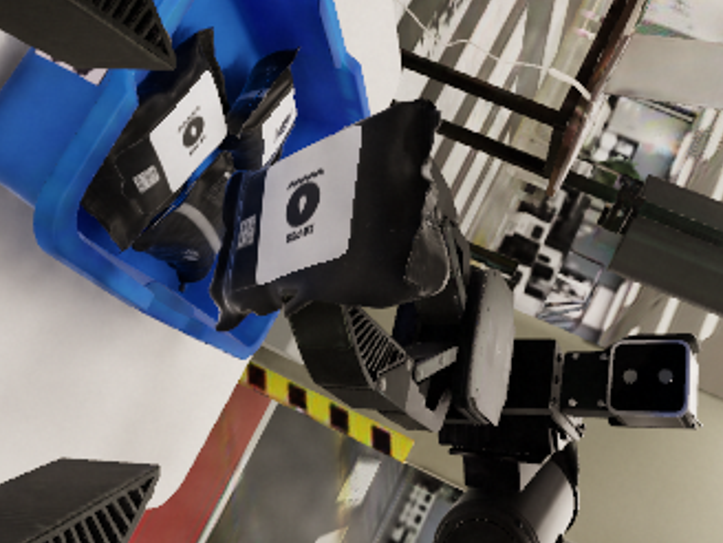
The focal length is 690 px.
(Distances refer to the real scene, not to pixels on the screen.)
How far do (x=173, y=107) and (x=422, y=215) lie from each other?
24.0 centimetres

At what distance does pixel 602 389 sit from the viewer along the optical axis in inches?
14.53

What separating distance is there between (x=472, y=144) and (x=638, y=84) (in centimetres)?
49.7

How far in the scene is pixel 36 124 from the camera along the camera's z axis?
1.101ft

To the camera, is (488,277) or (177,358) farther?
(177,358)

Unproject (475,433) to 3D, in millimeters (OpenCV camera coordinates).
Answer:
(76, 108, 452)

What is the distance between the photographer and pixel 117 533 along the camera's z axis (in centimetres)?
15.4

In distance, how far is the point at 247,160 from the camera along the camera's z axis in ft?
1.78

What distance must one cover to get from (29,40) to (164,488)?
67.4cm

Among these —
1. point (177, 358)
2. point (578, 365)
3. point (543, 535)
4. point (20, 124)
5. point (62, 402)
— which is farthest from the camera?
point (177, 358)

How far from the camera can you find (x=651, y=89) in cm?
132.5

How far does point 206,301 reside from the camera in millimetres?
598

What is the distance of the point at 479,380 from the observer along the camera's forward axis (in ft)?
1.11

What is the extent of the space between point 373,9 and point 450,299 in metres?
0.47

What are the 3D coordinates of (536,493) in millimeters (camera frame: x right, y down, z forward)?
(120, 152, 460)

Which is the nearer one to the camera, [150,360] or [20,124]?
[20,124]

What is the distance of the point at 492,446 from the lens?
447 millimetres
